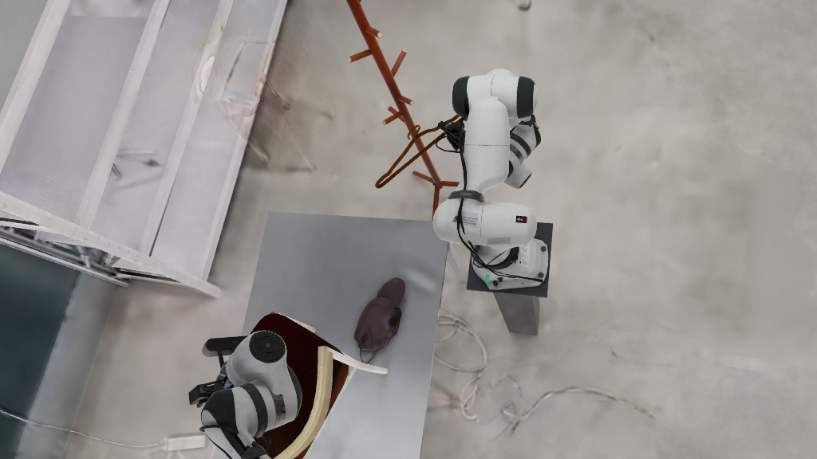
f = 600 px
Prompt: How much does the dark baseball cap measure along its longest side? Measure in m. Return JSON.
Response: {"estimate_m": 0.27}

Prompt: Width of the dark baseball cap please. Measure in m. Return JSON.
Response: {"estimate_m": 0.15}

